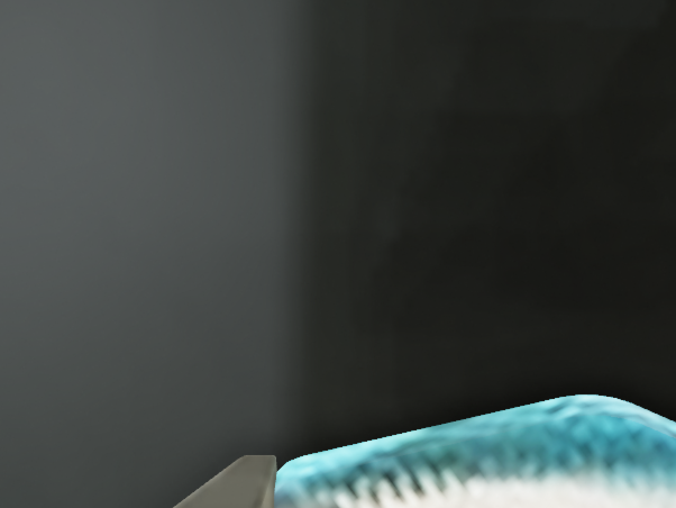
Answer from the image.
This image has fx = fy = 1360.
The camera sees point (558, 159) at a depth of 12.6 centimeters.
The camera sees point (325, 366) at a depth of 13.3 centimeters.
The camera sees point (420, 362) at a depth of 13.2 centimeters.
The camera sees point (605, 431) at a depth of 10.5 centimeters.
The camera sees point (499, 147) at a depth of 12.6 centimeters.
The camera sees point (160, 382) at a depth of 13.3 centimeters.
